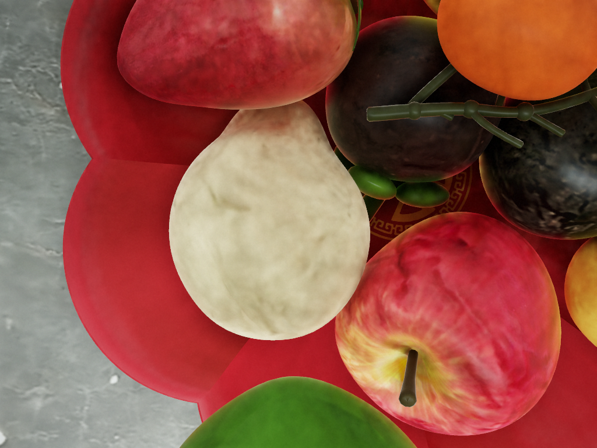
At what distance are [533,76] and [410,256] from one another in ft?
0.19

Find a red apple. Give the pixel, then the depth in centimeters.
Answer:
(494, 327), 13.7 centimeters

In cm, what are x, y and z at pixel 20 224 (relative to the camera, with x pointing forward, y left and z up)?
(21.0, 11.8, 0.0)

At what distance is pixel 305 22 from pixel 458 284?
0.275ft

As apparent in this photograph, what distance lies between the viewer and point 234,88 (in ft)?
0.48

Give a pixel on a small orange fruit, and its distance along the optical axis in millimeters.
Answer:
(541,66), 120 millimeters

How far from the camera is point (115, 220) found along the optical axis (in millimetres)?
171

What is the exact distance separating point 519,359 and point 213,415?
3.69 inches

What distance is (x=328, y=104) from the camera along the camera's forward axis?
0.17 meters

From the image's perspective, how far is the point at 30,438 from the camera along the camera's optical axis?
21.3 centimetres

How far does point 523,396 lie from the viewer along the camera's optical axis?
139mm

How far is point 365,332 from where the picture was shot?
15.6 cm

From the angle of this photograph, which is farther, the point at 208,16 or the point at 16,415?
the point at 16,415

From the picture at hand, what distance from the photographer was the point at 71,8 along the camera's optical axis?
15.9 centimetres

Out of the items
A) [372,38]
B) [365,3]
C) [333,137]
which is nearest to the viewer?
[372,38]

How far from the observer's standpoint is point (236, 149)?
0.15 meters

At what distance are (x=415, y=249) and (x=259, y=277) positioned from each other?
4.9 cm

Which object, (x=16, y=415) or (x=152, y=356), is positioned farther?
(x=16, y=415)

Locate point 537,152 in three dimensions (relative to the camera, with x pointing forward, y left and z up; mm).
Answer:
(159, -76, 23)

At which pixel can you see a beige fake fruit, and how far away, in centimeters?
(273, 272), 14.0 centimeters
